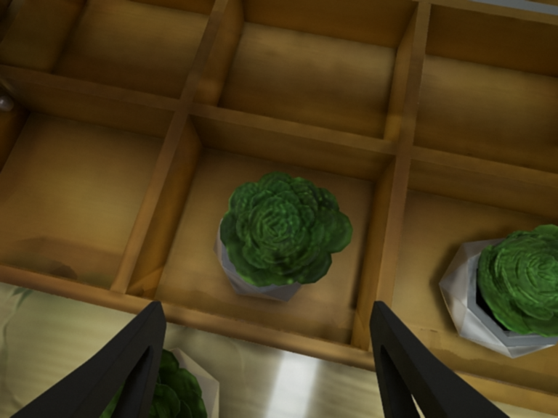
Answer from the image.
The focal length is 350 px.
Need the closer of the green succulent located at (289, 228) and the spot at pixel (127, 410) to the camera. -> I'd say the spot at pixel (127, 410).
What distance separates the green succulent located at (289, 228) from the spot at pixel (197, 297) (centimetres)? -> My estimate is 8.4 centimetres.
How far does the camera sit from the spot at pixel (43, 255) (centimetres)? -> I'd say 23.0 centimetres.
Estimate how far from the lens the spot at pixel (535, 232) is. Use centimetres. -> 19.6 centimetres from the camera.
how far away is the spot at pixel (450, 154) from the camera in this shot
Use centimetres. -> The camera is 20.3 centimetres from the spot at pixel (450, 154).
What distance separates the spot at pixel (65, 65) from the camera (centimetres)? -> That's 27.4 centimetres.
Checking: how far is the spot at pixel (123, 149) from my camera right now (centimetres)? -> The camera is 25.2 centimetres from the spot at pixel (123, 149).
What depth would a depth sensor at the camera report for the spot at pixel (197, 297) (centimetres)? -> 22.2 centimetres.
